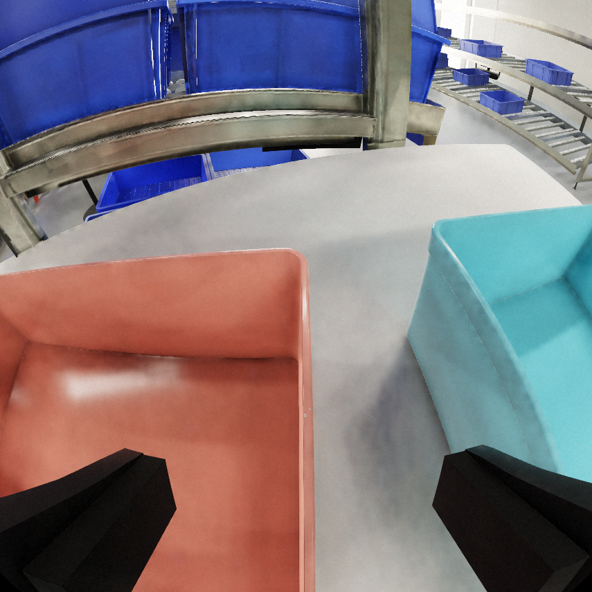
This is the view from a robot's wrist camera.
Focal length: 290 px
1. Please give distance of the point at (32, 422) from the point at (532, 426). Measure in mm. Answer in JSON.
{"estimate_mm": 349}
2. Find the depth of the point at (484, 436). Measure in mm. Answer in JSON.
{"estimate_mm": 111}
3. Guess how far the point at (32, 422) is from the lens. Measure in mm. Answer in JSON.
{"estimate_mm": 166}
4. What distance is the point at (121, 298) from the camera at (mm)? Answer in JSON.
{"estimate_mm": 154}
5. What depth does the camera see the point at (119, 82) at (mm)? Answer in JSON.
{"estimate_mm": 272}
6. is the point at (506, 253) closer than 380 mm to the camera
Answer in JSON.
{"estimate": true}
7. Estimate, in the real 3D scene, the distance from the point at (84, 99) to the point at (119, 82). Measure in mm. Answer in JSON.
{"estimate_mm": 59}
